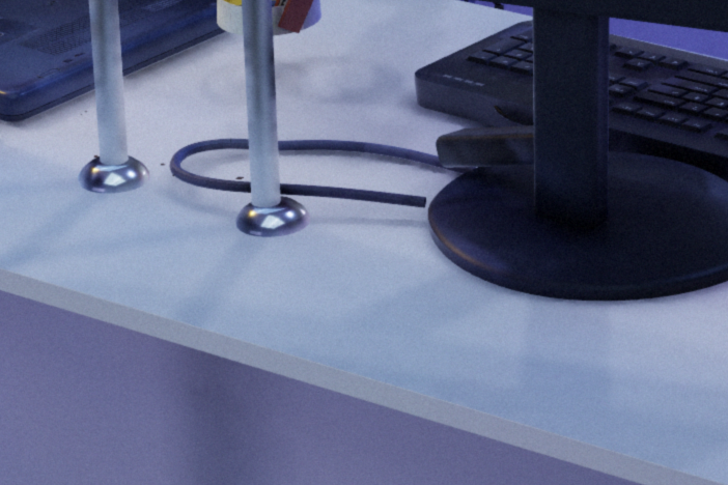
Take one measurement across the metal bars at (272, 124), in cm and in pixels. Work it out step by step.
True span: about 16.0 cm
Opposite edges: (272, 16), (272, 237)
Span in pixels = 237 - 16 = 221 px
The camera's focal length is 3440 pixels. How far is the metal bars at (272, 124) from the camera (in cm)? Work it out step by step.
Depth = focal length * true span / span in pixels = 3440 * 16.0 / 221 = 249.0 cm
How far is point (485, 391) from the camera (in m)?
2.233
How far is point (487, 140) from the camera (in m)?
2.457
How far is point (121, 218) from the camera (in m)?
2.500
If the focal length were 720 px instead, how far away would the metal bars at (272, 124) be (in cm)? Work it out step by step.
Depth = focal length * true span / span in pixels = 720 * 16.0 / 221 = 52.1 cm
